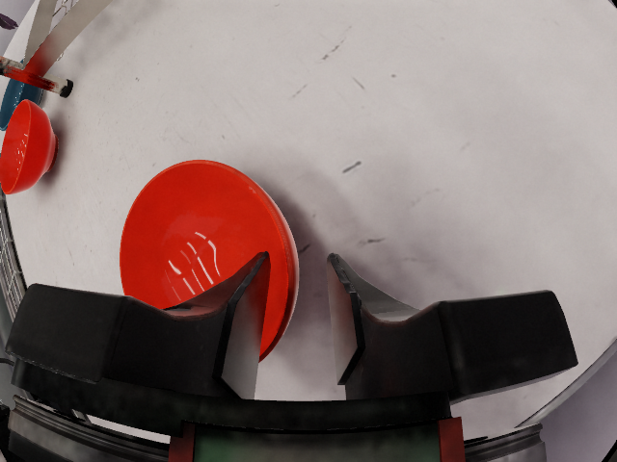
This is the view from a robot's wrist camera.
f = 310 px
Is the silver dish rack at column 69, row 28 more remote from the camera than the red bowl at column 38, row 142? Return a boolean.
False
Is point column 379, row 135 more remote from the camera than point column 101, row 281? Return a boolean.
False
Is point column 343, row 20 more remote from the camera than point column 144, row 64? Return a boolean.
False
Is point column 85, row 201 more remote from the camera than point column 399, row 195? Return a boolean.
True
Give the depth of point column 94, row 192 relative to the camera.
0.251 m.
